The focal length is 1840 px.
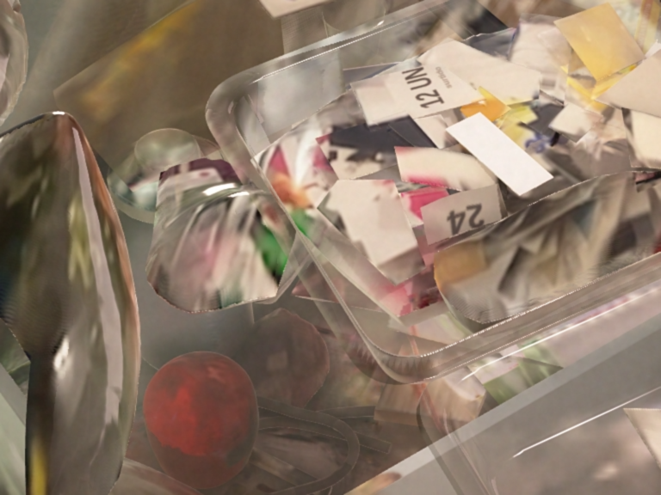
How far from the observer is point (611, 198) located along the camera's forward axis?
75.2cm

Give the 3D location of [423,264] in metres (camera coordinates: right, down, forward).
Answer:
(0.038, 0.007, 0.739)

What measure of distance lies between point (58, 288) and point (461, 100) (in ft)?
0.657

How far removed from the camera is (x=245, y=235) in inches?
30.32

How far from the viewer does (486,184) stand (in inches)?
30.68

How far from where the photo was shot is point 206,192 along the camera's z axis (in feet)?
2.628

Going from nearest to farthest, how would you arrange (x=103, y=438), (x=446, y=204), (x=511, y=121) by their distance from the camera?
(x=103, y=438) → (x=446, y=204) → (x=511, y=121)

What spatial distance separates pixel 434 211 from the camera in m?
0.754

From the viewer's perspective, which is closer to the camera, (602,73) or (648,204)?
(648,204)

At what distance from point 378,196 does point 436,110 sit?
60 mm

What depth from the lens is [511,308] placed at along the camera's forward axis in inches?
28.26

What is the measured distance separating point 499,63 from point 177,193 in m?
0.159

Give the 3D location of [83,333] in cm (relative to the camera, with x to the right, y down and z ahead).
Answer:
(-9.8, 3.4, 72.8)

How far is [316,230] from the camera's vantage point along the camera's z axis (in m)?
0.763

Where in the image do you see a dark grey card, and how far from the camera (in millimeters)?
[354, 145], 788 millimeters

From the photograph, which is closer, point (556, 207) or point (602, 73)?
point (556, 207)

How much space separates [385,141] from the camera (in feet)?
2.590

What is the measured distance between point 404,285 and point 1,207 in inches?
6.52
